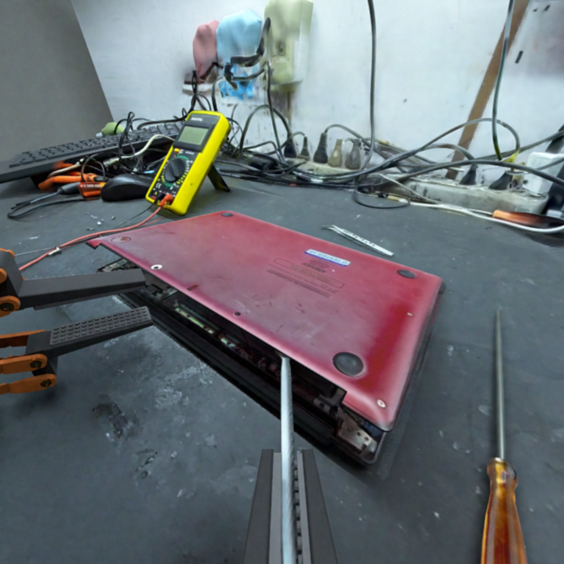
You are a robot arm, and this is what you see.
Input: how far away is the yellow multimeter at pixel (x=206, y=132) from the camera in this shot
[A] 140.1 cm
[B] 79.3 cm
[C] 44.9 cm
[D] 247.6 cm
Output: C
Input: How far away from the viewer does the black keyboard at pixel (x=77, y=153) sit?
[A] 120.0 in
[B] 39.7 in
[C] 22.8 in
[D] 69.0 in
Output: C
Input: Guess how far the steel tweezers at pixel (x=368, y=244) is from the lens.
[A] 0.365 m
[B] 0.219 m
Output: A
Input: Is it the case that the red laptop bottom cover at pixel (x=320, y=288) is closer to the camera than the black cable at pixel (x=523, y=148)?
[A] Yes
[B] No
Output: A
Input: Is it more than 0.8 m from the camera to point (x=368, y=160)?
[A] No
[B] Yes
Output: A
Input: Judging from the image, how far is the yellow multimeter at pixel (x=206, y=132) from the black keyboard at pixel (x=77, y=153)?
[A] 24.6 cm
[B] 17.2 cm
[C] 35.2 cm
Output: C
